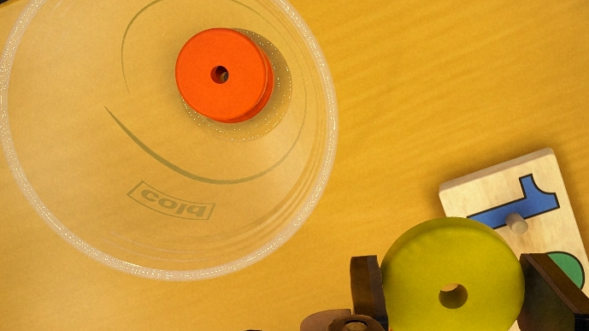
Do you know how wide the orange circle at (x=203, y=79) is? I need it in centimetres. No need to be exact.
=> 4 cm
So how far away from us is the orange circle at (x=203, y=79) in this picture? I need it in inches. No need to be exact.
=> The orange circle at (x=203, y=79) sits about 10 in away.
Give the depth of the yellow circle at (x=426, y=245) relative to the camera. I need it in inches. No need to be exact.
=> That's 6 in.
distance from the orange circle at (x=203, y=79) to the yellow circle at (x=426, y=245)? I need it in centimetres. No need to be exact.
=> It's about 13 cm.
